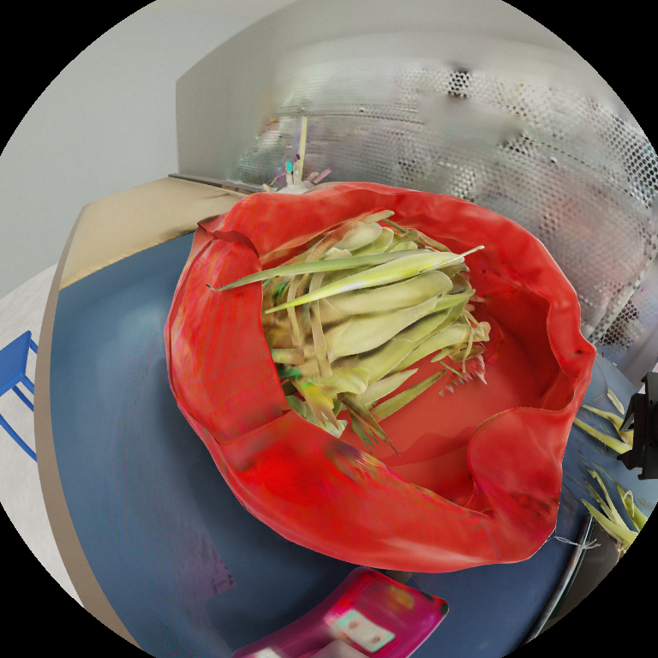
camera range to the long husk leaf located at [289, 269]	14.5 centimeters
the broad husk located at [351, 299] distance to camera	16.3 centimeters
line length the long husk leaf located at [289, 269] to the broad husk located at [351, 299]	4.4 centimeters
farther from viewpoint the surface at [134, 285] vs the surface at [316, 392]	the surface at [134, 285]
